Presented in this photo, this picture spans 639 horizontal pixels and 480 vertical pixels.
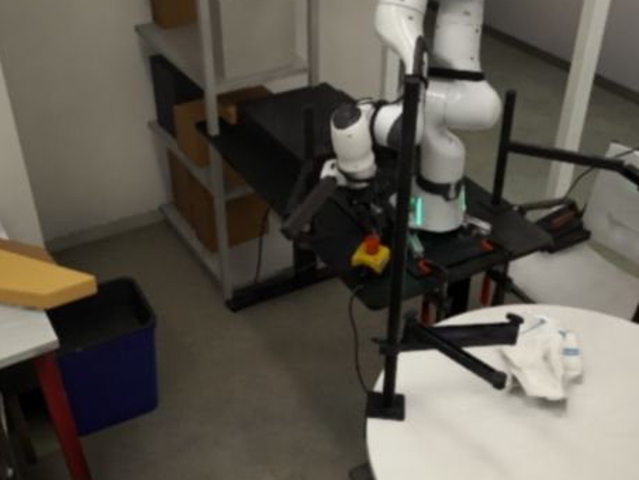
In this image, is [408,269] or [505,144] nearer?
[408,269]

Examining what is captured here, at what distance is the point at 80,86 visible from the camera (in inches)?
123.47

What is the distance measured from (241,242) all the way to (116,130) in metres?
0.706

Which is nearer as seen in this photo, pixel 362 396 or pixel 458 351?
pixel 458 351

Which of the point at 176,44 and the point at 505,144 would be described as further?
the point at 176,44

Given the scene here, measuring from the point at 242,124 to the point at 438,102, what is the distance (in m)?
0.962

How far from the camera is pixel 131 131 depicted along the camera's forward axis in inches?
131.92

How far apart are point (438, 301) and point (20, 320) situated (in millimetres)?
1058

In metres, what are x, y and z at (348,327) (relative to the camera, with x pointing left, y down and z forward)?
(-0.111, 0.337, 3.051)

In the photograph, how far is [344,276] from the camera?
6.660 feet

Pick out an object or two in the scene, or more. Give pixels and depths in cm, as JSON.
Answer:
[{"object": "emergency stop box", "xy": [369, 262], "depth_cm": 199.0}, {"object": "black rod stand", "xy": [406, 161], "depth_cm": 139.7}, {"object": "white towel", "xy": [541, 338], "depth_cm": 187.5}]

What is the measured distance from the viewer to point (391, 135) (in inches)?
69.69

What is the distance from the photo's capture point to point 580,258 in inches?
108.58

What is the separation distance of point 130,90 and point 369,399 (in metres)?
1.987

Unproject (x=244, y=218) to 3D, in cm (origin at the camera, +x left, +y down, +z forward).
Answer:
(31.4, -8.8, 329.2)

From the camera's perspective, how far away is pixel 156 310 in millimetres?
3121

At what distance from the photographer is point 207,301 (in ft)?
10.393

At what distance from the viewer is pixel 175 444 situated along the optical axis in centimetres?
256.6
